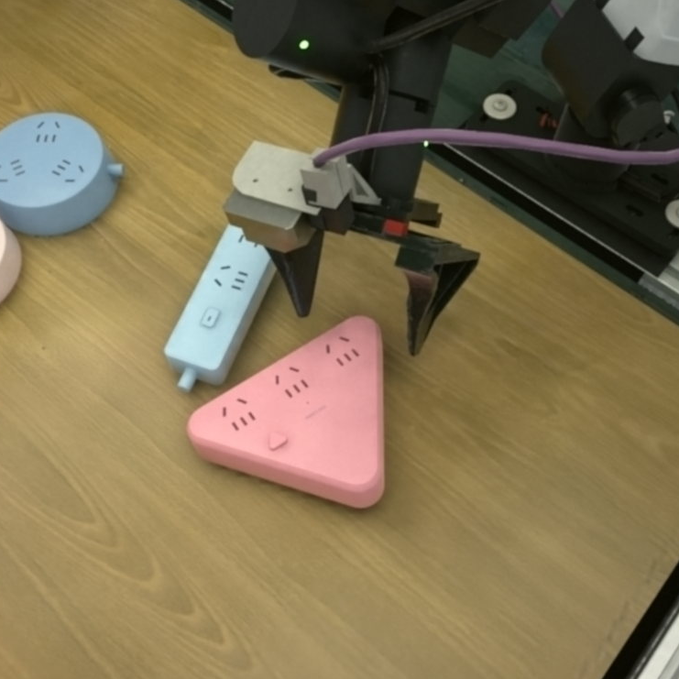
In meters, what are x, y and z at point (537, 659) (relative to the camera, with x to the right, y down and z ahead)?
(0.122, 0.198, 0.489)

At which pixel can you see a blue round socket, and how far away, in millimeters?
(66,177), 618 millimeters

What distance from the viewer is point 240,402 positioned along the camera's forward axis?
0.530m

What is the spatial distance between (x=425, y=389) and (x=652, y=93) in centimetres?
25.0

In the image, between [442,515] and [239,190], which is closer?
[239,190]

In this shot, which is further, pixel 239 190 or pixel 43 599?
pixel 43 599

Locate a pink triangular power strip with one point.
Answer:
(251, 431)

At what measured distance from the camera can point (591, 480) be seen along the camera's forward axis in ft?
1.776

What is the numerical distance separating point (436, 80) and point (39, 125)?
1.179ft

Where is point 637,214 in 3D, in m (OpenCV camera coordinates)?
(0.236, -0.099, 0.625)

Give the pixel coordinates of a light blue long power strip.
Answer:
(218, 325)

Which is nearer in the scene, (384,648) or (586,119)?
(384,648)

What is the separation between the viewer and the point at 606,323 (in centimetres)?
59.7

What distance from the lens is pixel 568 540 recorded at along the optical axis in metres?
0.523

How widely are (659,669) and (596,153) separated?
35.2cm

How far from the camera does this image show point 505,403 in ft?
1.861

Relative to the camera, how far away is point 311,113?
0.694m

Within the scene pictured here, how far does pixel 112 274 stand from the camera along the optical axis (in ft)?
2.026

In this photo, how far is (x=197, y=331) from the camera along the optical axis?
56.1cm

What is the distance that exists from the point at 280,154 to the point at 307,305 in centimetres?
16.5
